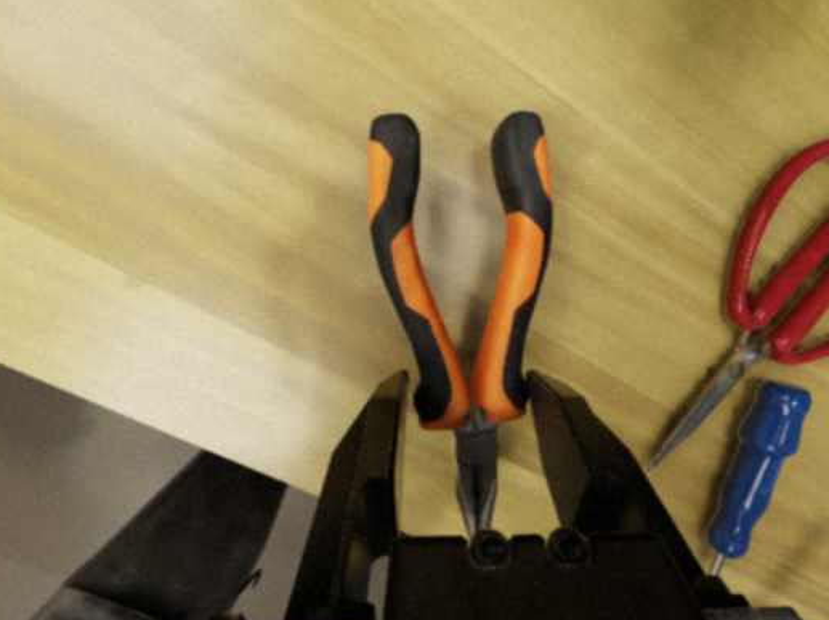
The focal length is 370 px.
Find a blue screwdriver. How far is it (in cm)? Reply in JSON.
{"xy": [762, 431], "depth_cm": 16.4}
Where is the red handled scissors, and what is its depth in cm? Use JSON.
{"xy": [800, 265], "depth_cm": 15.5}
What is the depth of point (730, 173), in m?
0.15
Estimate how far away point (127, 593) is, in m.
0.19
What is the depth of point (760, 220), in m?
0.15
